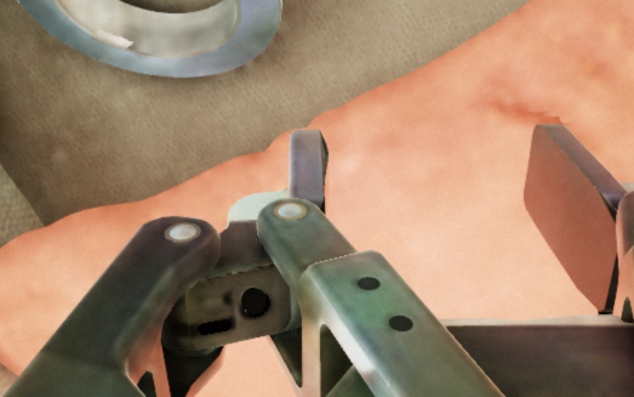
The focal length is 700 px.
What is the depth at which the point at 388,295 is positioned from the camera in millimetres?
93

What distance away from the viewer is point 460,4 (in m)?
0.339

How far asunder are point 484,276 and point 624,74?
75mm

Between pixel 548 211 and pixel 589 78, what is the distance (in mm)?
81

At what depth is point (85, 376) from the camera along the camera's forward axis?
0.281 ft

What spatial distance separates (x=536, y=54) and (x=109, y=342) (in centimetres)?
18.3

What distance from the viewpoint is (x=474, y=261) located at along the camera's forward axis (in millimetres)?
225

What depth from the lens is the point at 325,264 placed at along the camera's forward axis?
0.100 meters

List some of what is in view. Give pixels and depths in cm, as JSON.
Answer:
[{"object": "blue tape roll", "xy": [102, 16], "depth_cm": 30.6}]

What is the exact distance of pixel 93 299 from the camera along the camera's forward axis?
3.91 inches

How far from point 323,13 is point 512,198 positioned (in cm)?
15.6

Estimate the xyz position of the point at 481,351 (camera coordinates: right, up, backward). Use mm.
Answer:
(22, -20, -94)

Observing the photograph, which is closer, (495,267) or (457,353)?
(457,353)

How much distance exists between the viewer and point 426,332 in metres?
0.087

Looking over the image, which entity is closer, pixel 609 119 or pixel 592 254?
pixel 592 254

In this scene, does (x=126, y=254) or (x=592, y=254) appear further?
(x=592, y=254)

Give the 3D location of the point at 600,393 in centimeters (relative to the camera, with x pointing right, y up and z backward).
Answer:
(3.4, -2.4, -8.7)

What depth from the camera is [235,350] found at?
0.238 metres
